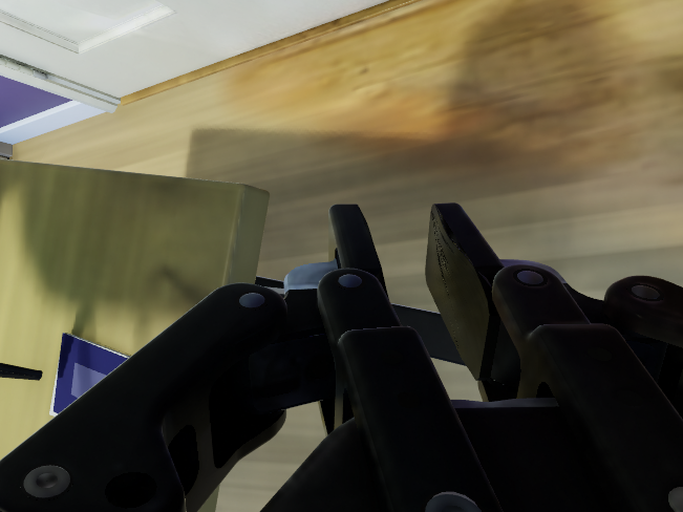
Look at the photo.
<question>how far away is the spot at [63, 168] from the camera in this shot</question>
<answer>0.434 metres</answer>
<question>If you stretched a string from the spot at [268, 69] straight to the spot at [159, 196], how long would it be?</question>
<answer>1.106 metres</answer>
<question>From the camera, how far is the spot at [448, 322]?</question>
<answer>0.155 metres</answer>
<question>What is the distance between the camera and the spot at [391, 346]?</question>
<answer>0.098 metres</answer>
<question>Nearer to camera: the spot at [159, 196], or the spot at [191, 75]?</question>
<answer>The spot at [159, 196]</answer>
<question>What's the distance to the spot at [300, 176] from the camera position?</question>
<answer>1.363 metres</answer>
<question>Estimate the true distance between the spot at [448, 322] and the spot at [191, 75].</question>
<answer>1.485 metres</answer>
